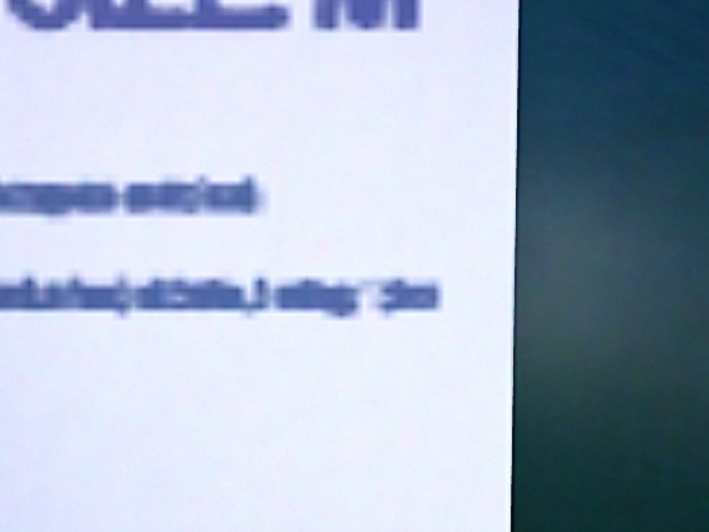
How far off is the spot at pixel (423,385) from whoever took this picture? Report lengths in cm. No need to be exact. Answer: 11 cm
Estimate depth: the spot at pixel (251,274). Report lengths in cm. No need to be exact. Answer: 11 cm
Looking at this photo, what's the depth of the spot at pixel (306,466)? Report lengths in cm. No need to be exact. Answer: 11 cm
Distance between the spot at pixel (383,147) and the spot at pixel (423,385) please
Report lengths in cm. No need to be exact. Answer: 2 cm
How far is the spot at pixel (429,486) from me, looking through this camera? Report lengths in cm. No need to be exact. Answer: 11 cm
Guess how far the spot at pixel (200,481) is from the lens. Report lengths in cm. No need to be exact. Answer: 11 cm
